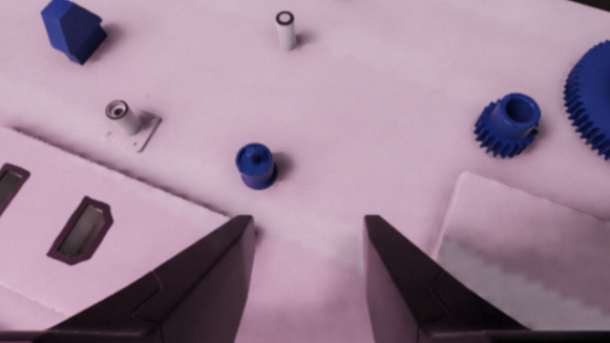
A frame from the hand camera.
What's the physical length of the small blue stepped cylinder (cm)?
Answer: 2.0 cm
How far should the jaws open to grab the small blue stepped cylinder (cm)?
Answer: 1.3 cm
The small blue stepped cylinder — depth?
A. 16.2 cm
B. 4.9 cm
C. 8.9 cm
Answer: A. 16.2 cm
